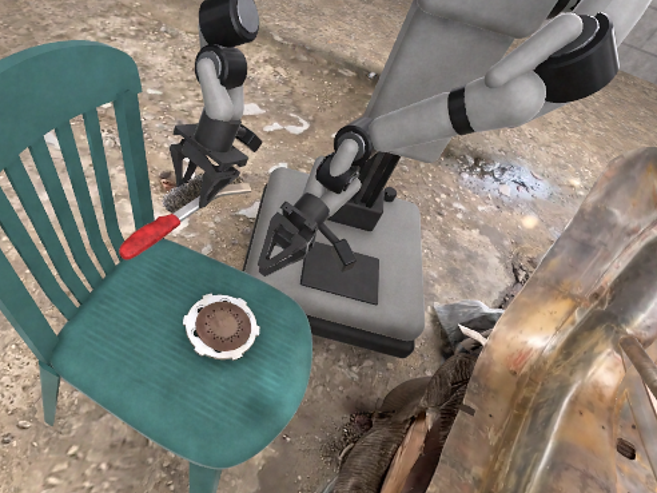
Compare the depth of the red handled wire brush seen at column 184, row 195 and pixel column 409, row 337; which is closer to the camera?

The red handled wire brush seen at column 184, row 195

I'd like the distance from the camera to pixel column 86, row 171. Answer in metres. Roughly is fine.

1.42 meters

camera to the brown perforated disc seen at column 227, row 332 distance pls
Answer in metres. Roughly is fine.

0.75 meters

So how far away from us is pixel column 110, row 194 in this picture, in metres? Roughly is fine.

0.73 meters

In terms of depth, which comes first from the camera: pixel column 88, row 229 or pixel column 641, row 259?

Pixel column 88, row 229

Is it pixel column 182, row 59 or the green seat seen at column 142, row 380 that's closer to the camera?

The green seat seen at column 142, row 380

